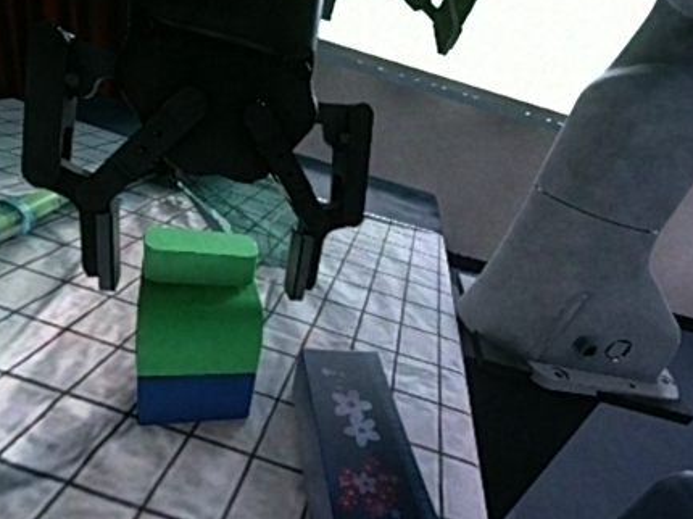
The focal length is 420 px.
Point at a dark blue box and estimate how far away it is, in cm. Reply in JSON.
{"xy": [348, 405], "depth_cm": 24.0}
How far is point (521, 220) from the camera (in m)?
0.381
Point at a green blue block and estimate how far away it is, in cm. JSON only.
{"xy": [221, 336], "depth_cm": 21.9}
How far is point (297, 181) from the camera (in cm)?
19.6
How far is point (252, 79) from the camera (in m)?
0.177
